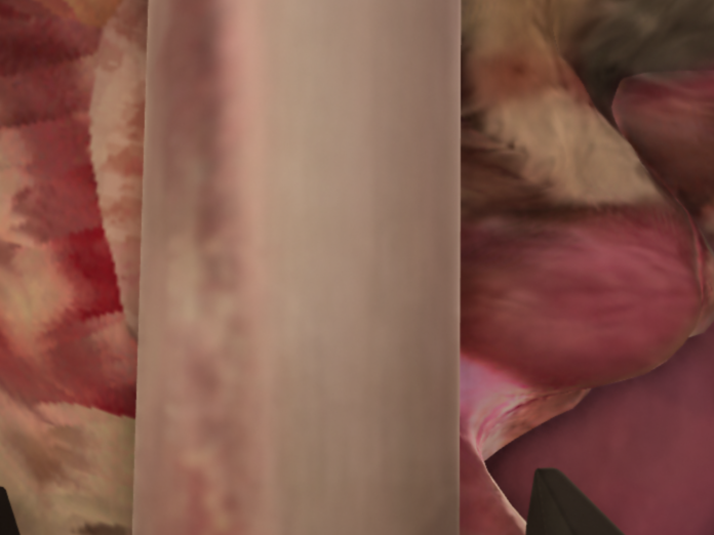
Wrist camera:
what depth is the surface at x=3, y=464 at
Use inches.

5.1 in

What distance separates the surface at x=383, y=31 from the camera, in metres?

0.093 m

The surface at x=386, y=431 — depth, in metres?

0.089 m

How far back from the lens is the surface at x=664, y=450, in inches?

6.2 in

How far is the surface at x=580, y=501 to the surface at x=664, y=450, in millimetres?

74 mm

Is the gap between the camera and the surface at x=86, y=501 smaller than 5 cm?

no

